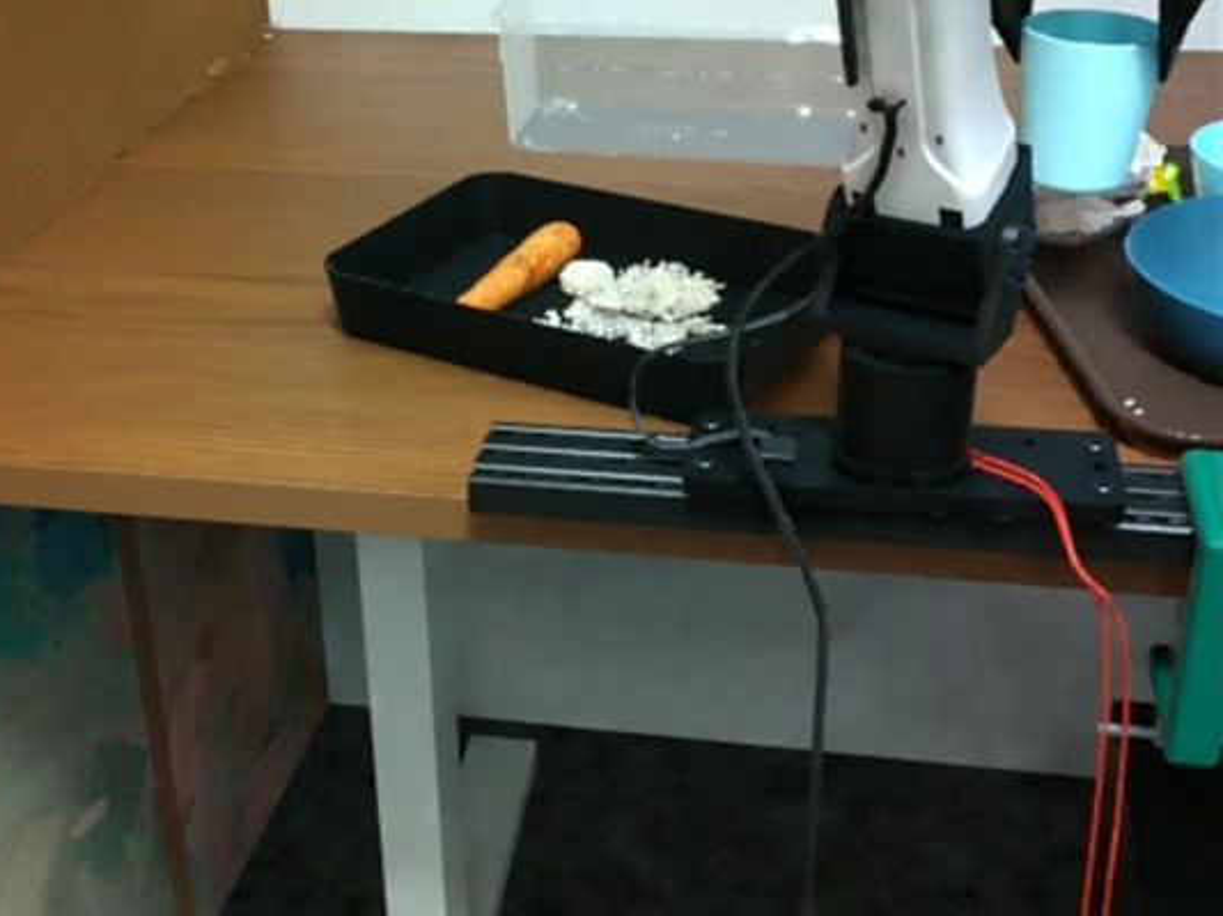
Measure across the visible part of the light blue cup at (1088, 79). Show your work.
True size: about 10.6 cm
Endpoints: (1088, 9), (1088, 194)
Apparent size = 194 - 9 = 185 px
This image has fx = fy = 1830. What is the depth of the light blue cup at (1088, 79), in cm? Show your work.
Distance from the camera = focal length * true size / apparent size = 1830 * 10.6 / 185 = 104.9 cm
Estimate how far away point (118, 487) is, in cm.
94.5
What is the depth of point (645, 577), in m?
1.852
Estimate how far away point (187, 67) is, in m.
1.462
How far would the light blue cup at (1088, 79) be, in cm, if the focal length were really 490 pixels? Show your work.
Distance from the camera = focal length * true size / apparent size = 490 * 10.6 / 185 = 28.1 cm
